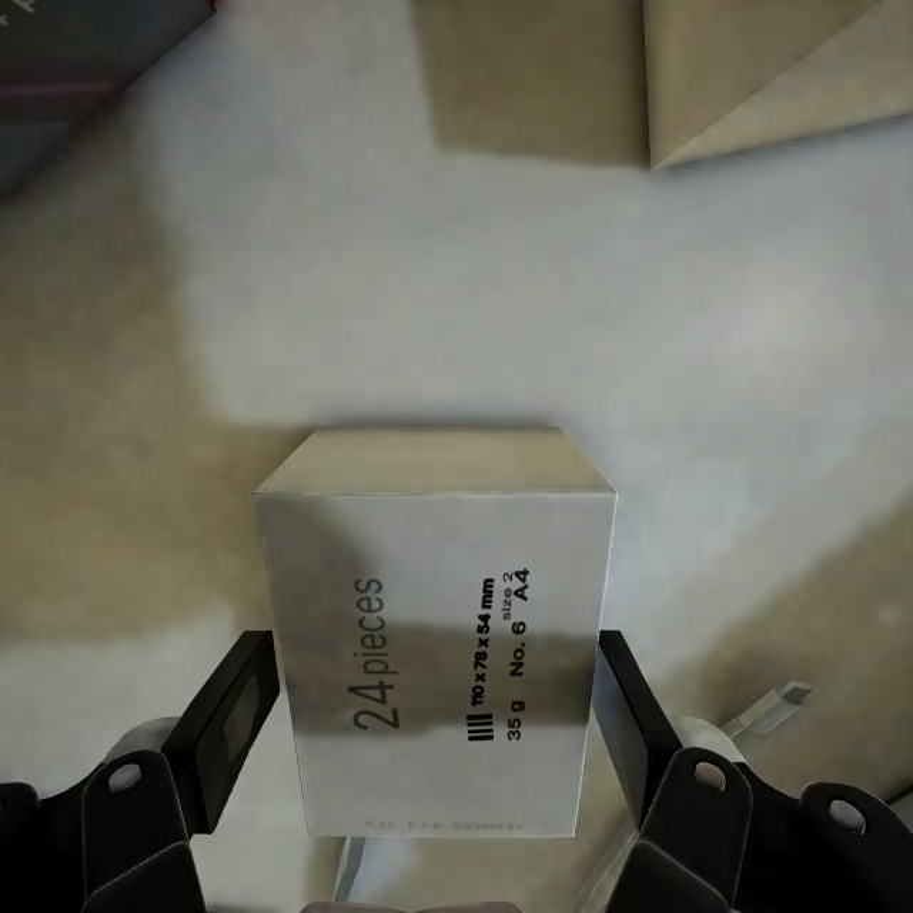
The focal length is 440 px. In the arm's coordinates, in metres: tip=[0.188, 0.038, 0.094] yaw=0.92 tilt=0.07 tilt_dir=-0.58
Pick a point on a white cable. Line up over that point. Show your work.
White cable: pixel (628, 835)
Going straight down, the gripper lands at: (438, 576)
Error right in the picture ≈ 0.083 m
Error up in the picture ≈ -0.129 m
Picture right, in the arm's axes = (cos(yaw), sin(yaw)) = (cos(0.92), sin(0.92)) = (0.606, 0.796)
Picture up, in the arm's axes = (-sin(yaw), cos(yaw)) = (-0.796, 0.606)
Move = error right · picture right + error up · picture up = 0.083 · (0.606, 0.796) + (-0.129) · (-0.796, 0.606) = (0.153, -0.012) m
Goal = tip + move = (0.188, 0.038) + (0.153, -0.012) = (0.341, 0.026) m
Distance to move = √(0.153² + (-0.012)²) = 0.153 m
Lined up to begin with (within 0.02 m)? 0.153 ≥ 0.02, so no
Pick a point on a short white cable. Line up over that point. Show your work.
Short white cable: pixel (759, 718)
Going straight down, the gripper lands at: (438, 576)
Error right in the picture ≈ 0.120 m
Error up in the picture ≈ -0.052 m
Picture right, in the arm's axes = (cos(yaw), sin(yaw)) = (cos(0.92), sin(0.92)) = (0.606, 0.796)
Picture up, in the arm's axes = (-sin(yaw), cos(yaw)) = (-0.796, 0.606)
Move = error right · picture right + error up · picture up = 0.120 · (0.606, 0.796) + (-0.052) · (-0.796, 0.606) = (0.114, 0.064) m
Goal = tip + move = (0.188, 0.038) + (0.114, 0.064) = (0.302, 0.102) m
Distance to move = √(0.114² + 0.064²) = 0.131 m
Lined up to begin with (within 0.02 m)? 0.131 ≥ 0.02, so no
